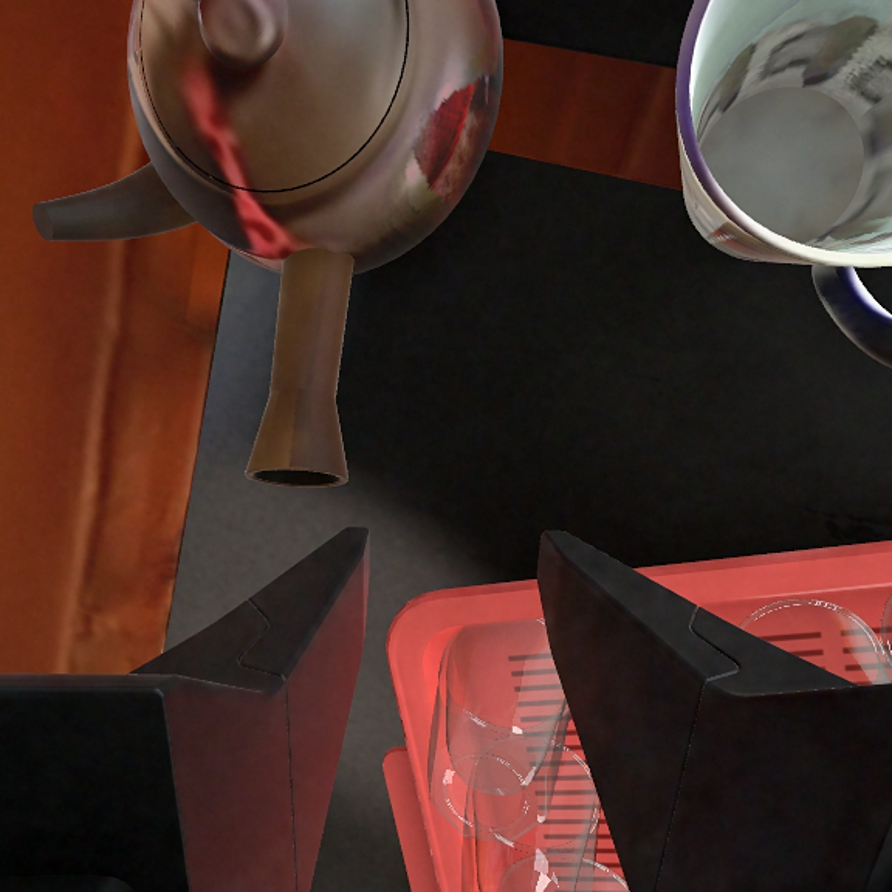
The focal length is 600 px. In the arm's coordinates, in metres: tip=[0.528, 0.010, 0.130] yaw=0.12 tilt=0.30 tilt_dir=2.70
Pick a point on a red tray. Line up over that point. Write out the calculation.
Red tray: at (824, 569)
Spot straight below the gripper: (514, 441)
Error right in the picture ~ 0.090 m
Error up in the picture ~ -0.020 m
Picture right, in the arm's axes = (cos(yaw), sin(yaw)) = (cos(0.12), sin(0.12)) = (0.993, 0.120)
Picture up, in the arm's axes = (-sin(yaw), cos(yaw)) = (-0.120, 0.993)
Move = error right * picture right + error up * picture up = 0.090 * (0.993, 0.120) + (-0.020) * (-0.120, 0.993) = (0.092, -0.009) m
Target = tip + move = (0.528, 0.010) + (0.092, -0.009) = (0.620, 0.001) m
Distance to move = sqrt(0.092**2 + (-0.009)**2) = 0.092 m
Lined up to begin with (within 0.02 m)? 0.092 >= 0.02, so no
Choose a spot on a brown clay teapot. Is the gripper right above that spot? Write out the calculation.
Brown clay teapot: at (299, 415)
Spot straight below the gripper: (514, 441)
Error right in the picture ~ -0.051 m
Error up in the picture ~ 0.017 m
Picture right, in the arm's axes = (cos(yaw), sin(yaw)) = (cos(0.12), sin(0.12)) = (0.993, 0.120)
Picture up, in the arm's axes = (-sin(yaw), cos(yaw)) = (-0.120, 0.993)
Move = error right * picture right + error up * picture up = -0.051 * (0.993, 0.120) + 0.017 * (-0.120, 0.993) = (-0.053, 0.011) m
Target = tip + move = (0.528, 0.010) + (-0.053, 0.011) = (0.475, 0.021) m
Distance to move = sqrt((-0.053)**2 + 0.011**2) = 0.054 m
Lined up (within 0.02 m)? 0.054 >= 0.02, so no
